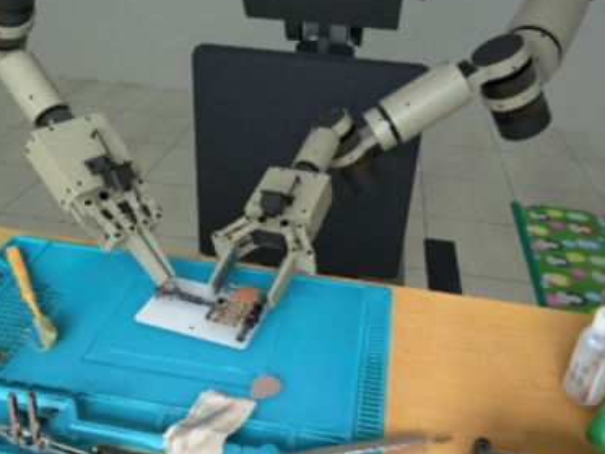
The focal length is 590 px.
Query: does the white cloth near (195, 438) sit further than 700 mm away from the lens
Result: nope
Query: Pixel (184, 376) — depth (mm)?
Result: 542 mm
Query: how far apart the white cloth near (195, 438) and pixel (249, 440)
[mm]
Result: 47 mm
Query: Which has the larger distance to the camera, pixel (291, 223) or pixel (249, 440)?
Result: pixel (291, 223)
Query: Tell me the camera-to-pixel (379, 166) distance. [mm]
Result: 865 mm
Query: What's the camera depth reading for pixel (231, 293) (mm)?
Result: 618 mm
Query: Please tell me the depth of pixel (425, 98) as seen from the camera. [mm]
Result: 799 mm
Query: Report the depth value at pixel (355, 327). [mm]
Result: 612 mm
